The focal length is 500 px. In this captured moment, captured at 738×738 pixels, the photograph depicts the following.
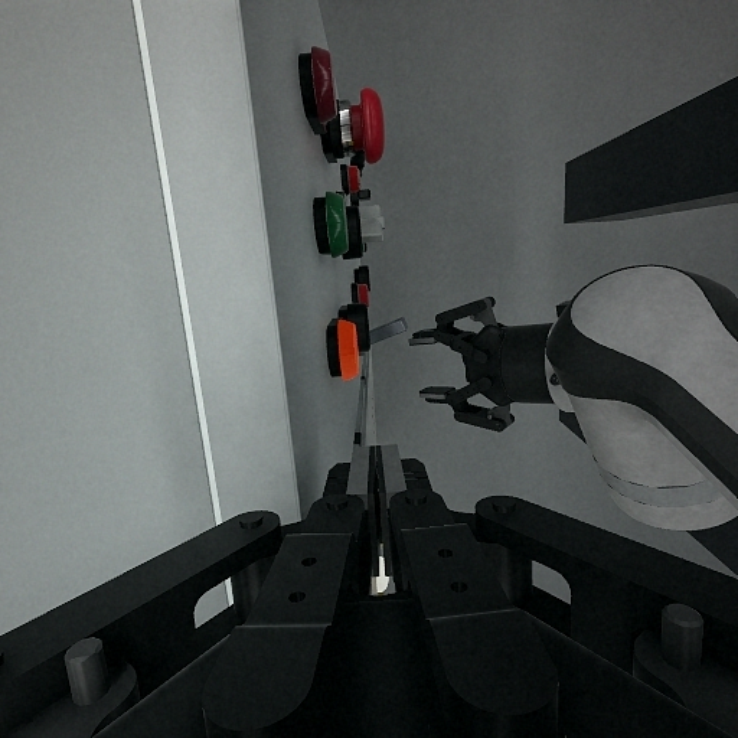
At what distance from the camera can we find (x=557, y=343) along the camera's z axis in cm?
30.0

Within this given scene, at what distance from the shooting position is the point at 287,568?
0.266 ft

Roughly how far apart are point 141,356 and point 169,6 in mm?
79

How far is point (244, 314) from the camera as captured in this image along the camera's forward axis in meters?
0.124

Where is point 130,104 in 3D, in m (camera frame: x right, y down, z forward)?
(-0.054, -0.060, 0.114)

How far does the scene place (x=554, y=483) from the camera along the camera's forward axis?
1900 mm

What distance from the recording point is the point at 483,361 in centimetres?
49.4

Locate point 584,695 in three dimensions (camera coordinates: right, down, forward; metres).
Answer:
(0.026, 0.039, 0.061)

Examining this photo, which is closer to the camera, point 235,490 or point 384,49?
point 235,490

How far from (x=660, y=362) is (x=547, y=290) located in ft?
5.240

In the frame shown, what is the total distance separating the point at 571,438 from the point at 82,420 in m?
1.932

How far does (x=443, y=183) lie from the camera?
167.7 cm

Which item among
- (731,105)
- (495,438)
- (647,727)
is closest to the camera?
(647,727)

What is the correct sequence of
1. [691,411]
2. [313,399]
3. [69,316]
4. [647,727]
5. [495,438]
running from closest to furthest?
[647,727] < [69,316] < [313,399] < [691,411] < [495,438]

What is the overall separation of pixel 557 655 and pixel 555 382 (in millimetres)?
369

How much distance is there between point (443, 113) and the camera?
163.1cm

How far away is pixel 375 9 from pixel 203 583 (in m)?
1.878

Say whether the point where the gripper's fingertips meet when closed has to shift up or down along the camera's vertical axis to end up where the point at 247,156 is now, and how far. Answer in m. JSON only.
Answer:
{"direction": "up", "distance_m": 0.084}

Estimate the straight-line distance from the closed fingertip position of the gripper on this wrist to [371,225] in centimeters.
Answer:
28.3

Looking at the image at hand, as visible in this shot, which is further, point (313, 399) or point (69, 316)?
point (313, 399)

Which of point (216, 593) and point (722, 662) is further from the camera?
point (216, 593)

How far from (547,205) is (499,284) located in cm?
29.9

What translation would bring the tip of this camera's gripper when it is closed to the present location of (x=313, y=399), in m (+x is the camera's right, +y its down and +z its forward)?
(-0.022, -0.024, 0.024)

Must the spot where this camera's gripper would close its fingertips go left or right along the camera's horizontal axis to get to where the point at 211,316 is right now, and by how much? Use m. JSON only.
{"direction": "left", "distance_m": 0.042}

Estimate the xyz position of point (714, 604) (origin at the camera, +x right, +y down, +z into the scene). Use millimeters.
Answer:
(50, 34, 73)

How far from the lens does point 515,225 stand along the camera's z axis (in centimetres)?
170.3

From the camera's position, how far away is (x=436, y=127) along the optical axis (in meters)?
1.640
